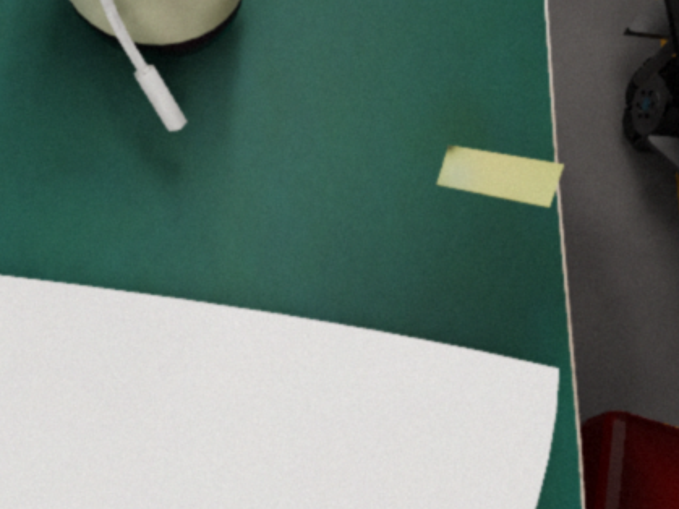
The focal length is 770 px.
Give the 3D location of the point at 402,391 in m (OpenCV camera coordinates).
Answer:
(0.022, 0.047, 0.260)

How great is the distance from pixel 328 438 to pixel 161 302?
0.233ft

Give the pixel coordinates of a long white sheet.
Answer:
(258,436)

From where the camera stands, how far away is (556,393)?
0.270 metres

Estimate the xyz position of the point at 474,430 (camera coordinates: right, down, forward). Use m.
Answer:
(0.046, 0.060, 0.259)

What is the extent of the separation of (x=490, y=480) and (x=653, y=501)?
0.374m

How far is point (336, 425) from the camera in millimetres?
252

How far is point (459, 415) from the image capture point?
260mm

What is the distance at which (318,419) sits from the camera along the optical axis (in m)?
0.251

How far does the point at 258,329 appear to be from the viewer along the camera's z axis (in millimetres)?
259

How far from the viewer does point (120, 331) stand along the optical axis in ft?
0.823

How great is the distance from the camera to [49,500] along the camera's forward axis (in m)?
0.229

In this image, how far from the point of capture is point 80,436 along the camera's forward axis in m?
0.237
